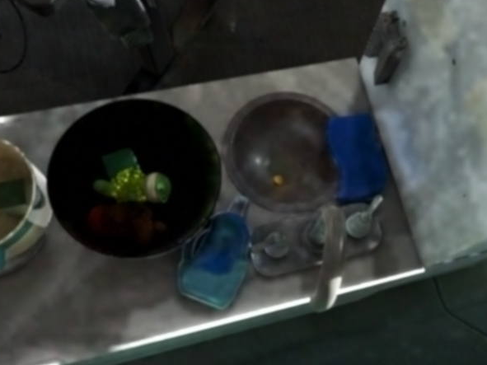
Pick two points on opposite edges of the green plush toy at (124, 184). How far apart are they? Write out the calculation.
Actual size: about 7.9 cm
Edge pixels: (93, 184), (170, 184)
Size in pixels = 170 - 93 = 77 px
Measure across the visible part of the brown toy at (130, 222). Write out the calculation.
Actual size: about 5.4 cm
Edge pixels: (113, 204), (149, 242)
Size in pixels = sqrt((149 - 113)^2 + (242 - 204)^2) = 52 px
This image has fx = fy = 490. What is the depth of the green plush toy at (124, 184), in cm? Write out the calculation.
Distance from the camera = focal length * actual size / size in pixels = 490 * 7.9 / 77 = 50.3 cm
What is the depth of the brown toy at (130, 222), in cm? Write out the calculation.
Distance from the camera = focal length * actual size / size in pixels = 490 * 5.4 / 52 = 50.9 cm
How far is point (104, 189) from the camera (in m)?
0.517
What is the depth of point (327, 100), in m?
0.644
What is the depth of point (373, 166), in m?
0.605
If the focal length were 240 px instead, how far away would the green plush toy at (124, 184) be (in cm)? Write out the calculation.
Distance from the camera = focal length * actual size / size in pixels = 240 * 7.9 / 77 = 24.6 cm
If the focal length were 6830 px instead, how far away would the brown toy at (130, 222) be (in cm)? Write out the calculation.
Distance from the camera = focal length * actual size / size in pixels = 6830 * 5.4 / 52 = 709.3 cm
